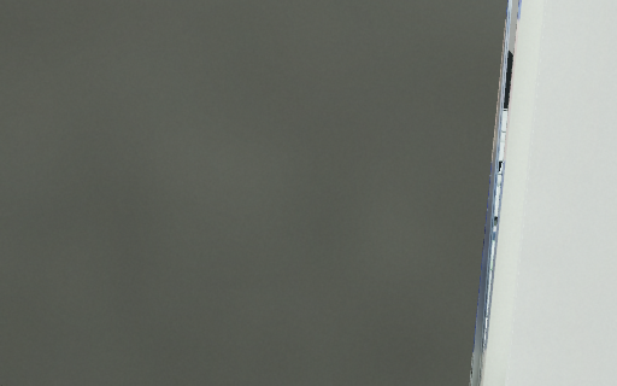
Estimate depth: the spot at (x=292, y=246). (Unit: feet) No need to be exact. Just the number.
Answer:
11
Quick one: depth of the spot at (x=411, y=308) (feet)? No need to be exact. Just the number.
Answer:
11
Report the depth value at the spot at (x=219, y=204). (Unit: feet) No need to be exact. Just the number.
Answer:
11
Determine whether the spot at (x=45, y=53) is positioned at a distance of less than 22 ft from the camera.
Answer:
yep
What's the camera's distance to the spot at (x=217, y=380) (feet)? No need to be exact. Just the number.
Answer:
11
